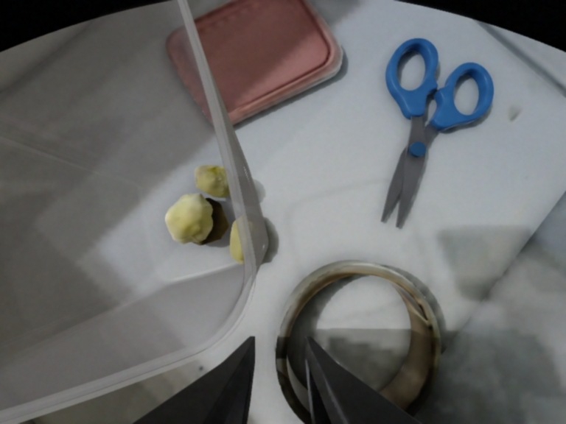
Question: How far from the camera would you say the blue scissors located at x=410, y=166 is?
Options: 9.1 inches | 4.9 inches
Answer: 4.9 inches

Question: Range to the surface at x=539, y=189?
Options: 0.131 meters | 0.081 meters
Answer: 0.131 meters

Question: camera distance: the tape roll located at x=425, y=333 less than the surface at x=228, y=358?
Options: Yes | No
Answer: No

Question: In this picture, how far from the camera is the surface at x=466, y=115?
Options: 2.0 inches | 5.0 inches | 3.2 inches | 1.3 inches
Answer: 5.0 inches

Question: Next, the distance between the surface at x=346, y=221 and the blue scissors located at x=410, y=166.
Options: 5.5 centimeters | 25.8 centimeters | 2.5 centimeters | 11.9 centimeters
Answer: 5.5 centimeters

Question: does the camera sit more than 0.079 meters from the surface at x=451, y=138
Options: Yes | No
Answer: Yes

